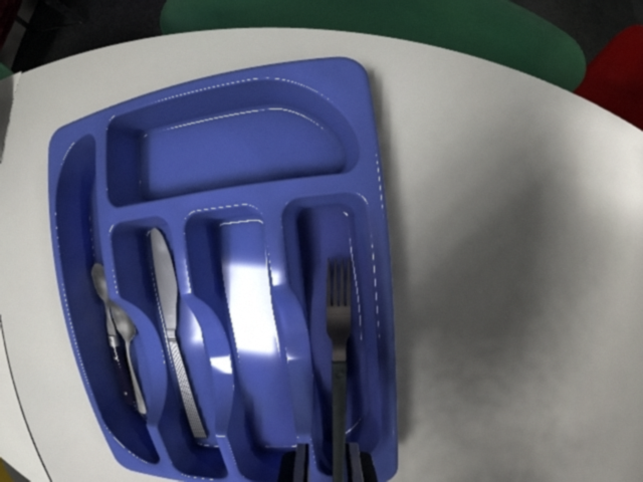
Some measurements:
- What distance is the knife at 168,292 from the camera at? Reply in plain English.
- In this image, the depth of the knife at 168,292 is roughly 238 mm.
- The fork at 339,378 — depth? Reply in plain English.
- Measured from the camera, the fork at 339,378 is 219 mm away.
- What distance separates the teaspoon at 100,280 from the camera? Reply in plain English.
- The z-distance from the camera to the teaspoon at 100,280 is 239 mm.
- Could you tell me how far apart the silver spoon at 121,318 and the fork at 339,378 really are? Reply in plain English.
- The vector from the silver spoon at 121,318 to the fork at 339,378 has a length of 205 mm.
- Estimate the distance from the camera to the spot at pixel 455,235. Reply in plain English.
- From where the picture was taken, the spot at pixel 455,235 is about 236 mm away.
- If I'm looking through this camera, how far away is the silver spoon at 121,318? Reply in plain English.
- From the viewpoint of this photo, the silver spoon at 121,318 is 241 mm away.
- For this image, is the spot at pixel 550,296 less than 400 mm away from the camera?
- Yep.
